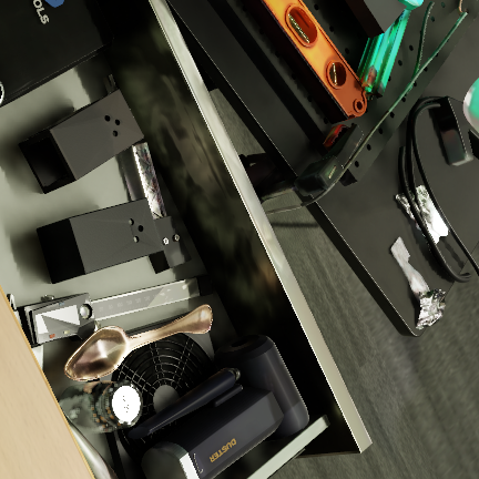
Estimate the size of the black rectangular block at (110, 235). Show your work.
Real size ≈ 9.2 cm
Edge pixels: (44, 256), (155, 222)
Size in pixels = √((155 − 44)² + (256 − 222)²) = 116 px
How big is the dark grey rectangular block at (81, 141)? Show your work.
Real size ≈ 9.1 cm
Edge pixels: (32, 170), (131, 113)
Size in pixels = √((131 − 32)² + (170 − 113)²) = 114 px
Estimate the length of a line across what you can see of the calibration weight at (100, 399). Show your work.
Real size ≈ 3.8 cm
Edge pixels: (98, 381), (105, 432)
Size in pixels = √((105 − 98)² + (432 − 381)²) = 51 px
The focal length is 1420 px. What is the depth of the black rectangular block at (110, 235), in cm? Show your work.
Distance = focal length × real size / size in pixels = 1420 × 9.2 / 116 = 112.6 cm
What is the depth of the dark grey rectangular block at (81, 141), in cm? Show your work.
Distance = focal length × real size / size in pixels = 1420 × 9.1 / 114 = 113.4 cm
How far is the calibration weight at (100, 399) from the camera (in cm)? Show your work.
Distance = focal length × real size / size in pixels = 1420 × 3.8 / 51 = 105.8 cm
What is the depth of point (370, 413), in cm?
243.1
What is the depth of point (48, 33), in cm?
110.7
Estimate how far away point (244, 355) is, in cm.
114.1
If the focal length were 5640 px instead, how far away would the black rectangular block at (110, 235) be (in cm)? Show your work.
Distance = focal length × real size / size in pixels = 5640 × 9.2 / 116 = 447.3 cm
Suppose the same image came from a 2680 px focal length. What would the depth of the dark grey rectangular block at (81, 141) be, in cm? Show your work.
Distance = focal length × real size / size in pixels = 2680 × 9.1 / 114 = 213.9 cm
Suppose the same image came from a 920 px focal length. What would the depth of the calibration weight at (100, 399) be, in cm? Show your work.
Distance = focal length × real size / size in pixels = 920 × 3.8 / 51 = 68.5 cm
